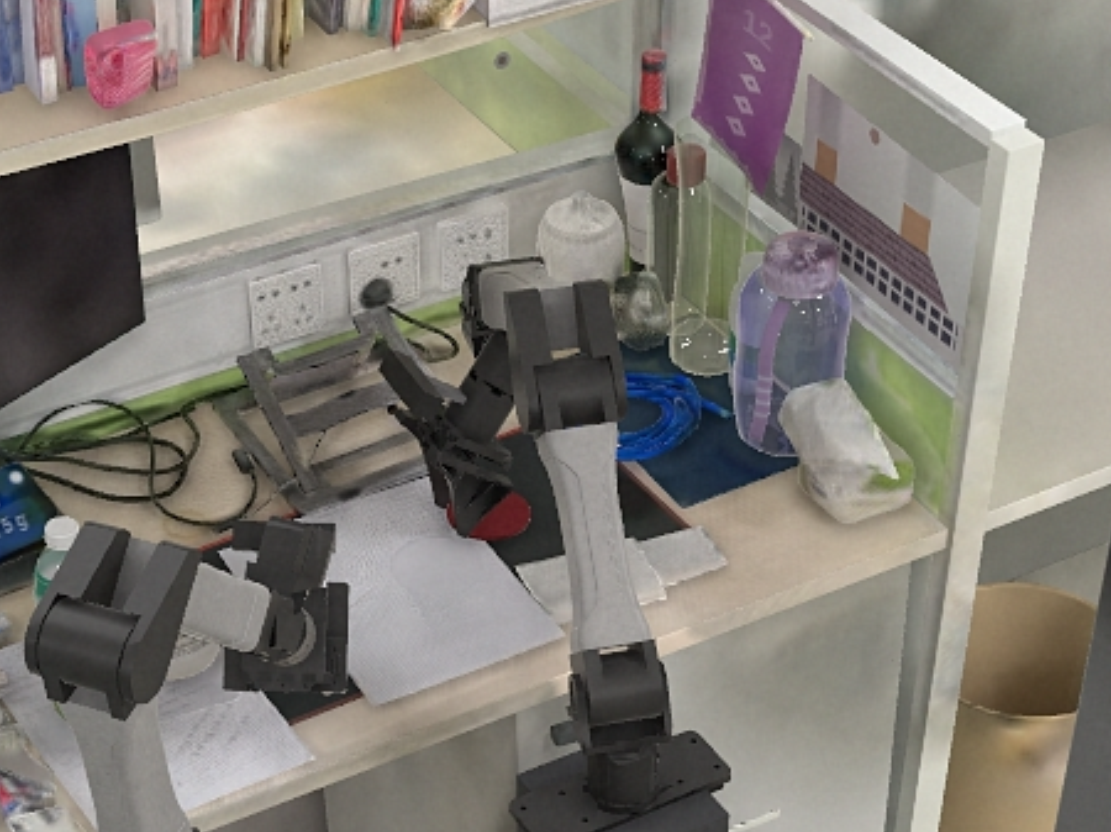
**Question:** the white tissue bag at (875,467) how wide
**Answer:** I'd say 0.16 metres.

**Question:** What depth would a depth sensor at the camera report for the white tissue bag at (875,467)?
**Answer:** About 2.45 metres from the camera.

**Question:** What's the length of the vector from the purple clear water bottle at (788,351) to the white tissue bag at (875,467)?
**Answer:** My estimate is 0.16 metres.

